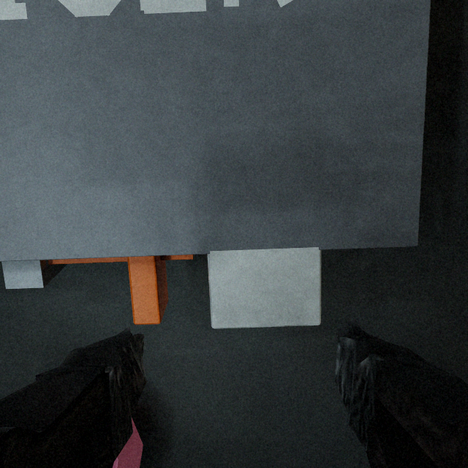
pixel (363,82) left-right relation to gripper: Right.
TCP advance needed to reach pixel (363,82): 3.1 centimetres.
fingertip move to pixel (173,79): Left: 1.9 centimetres / up: 6.9 centimetres / forward: 3.2 centimetres.
pixel (336,157) camera distance: 15.6 centimetres.
alignment offset from the tool axis to pixel (336,157): Right: 2.9 centimetres / up: 4.7 centimetres.
